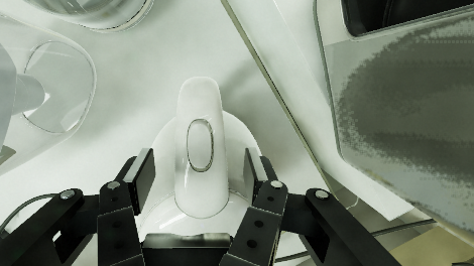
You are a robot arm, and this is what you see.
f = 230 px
### What distance lies between the spot at pixel (170,62) and the tips of the gripper?
24 cm.

### Relative to the hand, does the spot at pixel (115,144) fall on the left or right?
Left.

### State the lateral offset of the spot at pixel (108,52) with respect to the gripper tips.
Left by 15 cm.

### Approach-axis distance from fingertips to the spot at pixel (115,144), please.
21 cm.

### What is the projected distance from the fingertips to the spot at pixel (108,52) along the approach direction?
24 cm.

